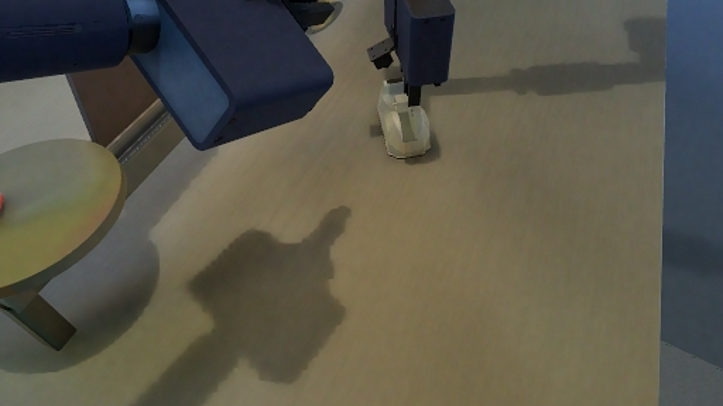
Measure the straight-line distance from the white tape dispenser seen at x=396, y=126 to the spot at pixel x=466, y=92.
7.1 in
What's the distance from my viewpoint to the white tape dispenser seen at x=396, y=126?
25.3 in
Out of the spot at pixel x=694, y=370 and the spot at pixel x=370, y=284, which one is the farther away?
The spot at pixel x=694, y=370
